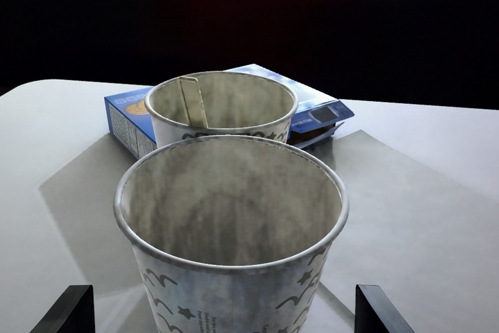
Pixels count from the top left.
From the hand camera's perspective, the spot at (379, 140) is offset from the gripper centerline by two centimetres up.
Relative to where the jaws point in the wrist view, the wooden stirrer at (188, 99) is seven centimetres up.
With respect to the fingers, the wooden stirrer at (188, 99) is located on the left.
To center on the paper coffee cup at (195, 223), the arm must translate left.
In the end effector's own frame, reaching the spot at (236, 198) takes a move of one centimetre right, two centimetres up and six centimetres forward.
To point straight at the spot at (245, 141), the robot's hand shifts in its camera picture up.
Counting only the direction the gripper points, the paper coffee cup at (195, 223) is ahead of the jaw tips by six centimetres.
